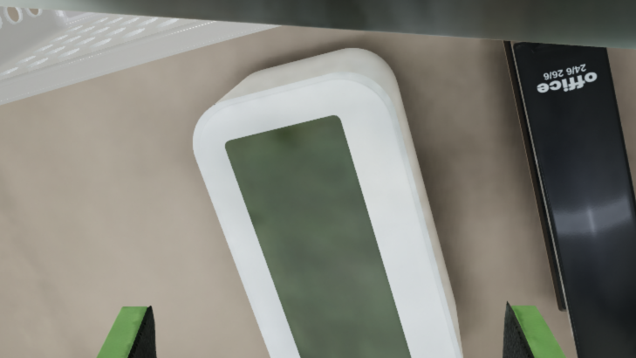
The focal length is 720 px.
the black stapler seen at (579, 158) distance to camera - 23.0 centimetres
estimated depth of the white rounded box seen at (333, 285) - 26.1 centimetres
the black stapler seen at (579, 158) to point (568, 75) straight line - 2.7 centimetres
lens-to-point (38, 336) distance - 35.8 centimetres
